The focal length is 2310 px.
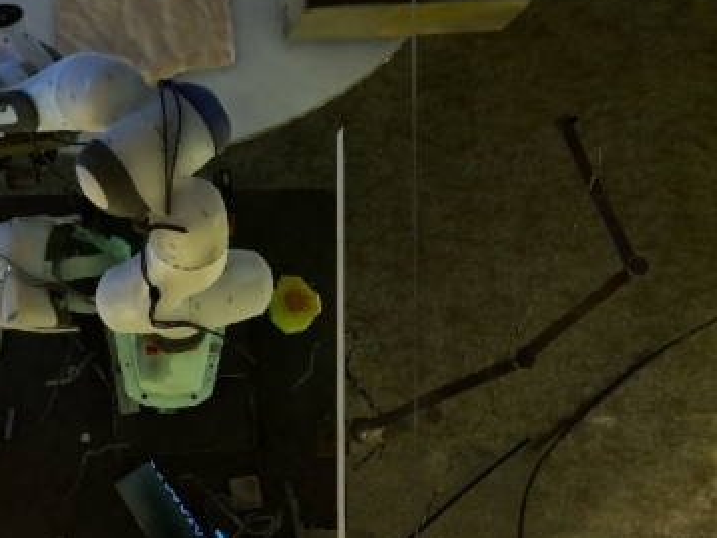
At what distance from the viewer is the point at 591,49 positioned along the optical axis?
466.9cm

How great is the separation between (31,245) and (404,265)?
3.993ft

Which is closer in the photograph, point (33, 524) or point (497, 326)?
point (33, 524)

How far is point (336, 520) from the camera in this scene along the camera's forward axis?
3.75 meters

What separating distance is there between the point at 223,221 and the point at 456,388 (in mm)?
547

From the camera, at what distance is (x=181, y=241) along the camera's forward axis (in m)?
3.10

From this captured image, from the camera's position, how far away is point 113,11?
149.49 inches

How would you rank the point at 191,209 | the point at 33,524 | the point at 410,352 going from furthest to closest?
the point at 410,352 → the point at 33,524 → the point at 191,209

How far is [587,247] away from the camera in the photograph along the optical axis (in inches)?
182.15

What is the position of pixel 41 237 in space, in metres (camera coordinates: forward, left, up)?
(3.518, 0.485, 0.048)

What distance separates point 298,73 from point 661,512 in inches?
51.55

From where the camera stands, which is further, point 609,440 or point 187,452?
point 609,440

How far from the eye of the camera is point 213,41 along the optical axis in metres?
3.82

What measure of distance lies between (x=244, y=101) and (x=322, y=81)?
136 mm

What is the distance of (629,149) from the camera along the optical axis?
15.289 ft

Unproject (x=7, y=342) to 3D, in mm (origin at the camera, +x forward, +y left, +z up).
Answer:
(3702, 566, -118)

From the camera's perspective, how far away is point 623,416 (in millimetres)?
4603
